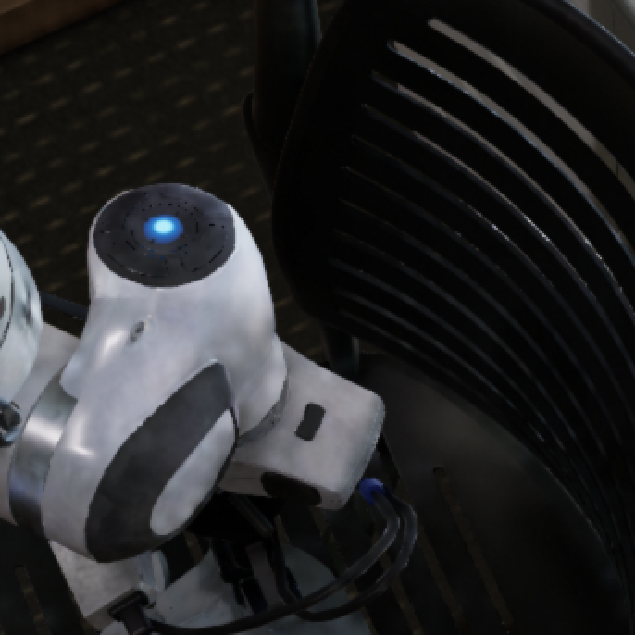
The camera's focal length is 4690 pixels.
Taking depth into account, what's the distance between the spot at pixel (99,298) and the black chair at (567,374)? 0.36 m
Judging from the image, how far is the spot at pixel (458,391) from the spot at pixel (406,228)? 0.14 m
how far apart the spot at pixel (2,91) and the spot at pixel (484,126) 1.12 m
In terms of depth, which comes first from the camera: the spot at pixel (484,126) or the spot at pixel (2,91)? the spot at pixel (484,126)
